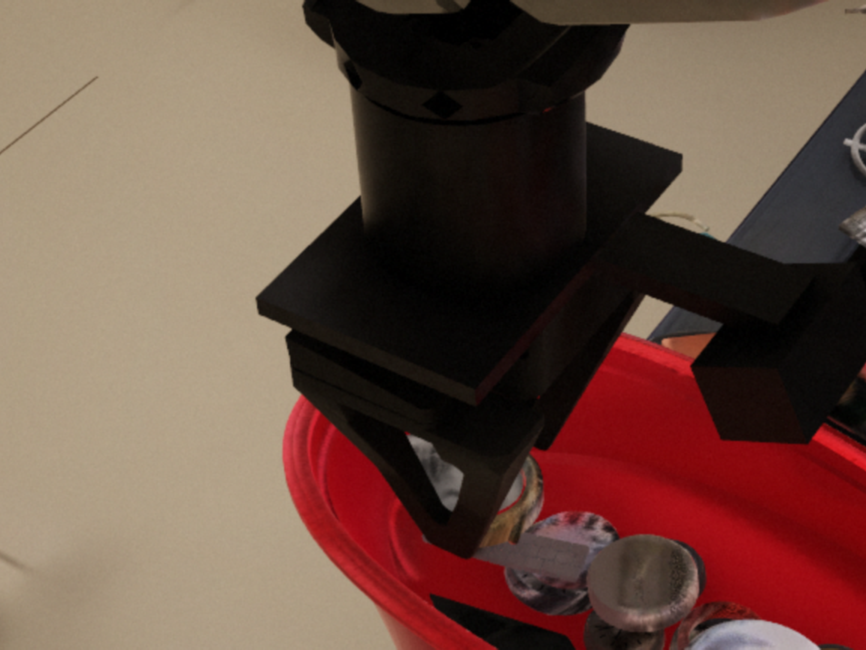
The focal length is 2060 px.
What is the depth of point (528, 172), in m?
0.487
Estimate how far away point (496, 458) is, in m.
0.509
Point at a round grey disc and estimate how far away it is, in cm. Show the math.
Pixel: (633, 574)
Endpoints: (586, 583), (698, 583)
Span in the image = 698 - 586 = 112 px
Physical span: about 3.2 cm
Depth = focal length * physical span / span in the image = 2060 * 3.2 / 112 = 58.9 cm
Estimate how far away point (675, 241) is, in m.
0.498
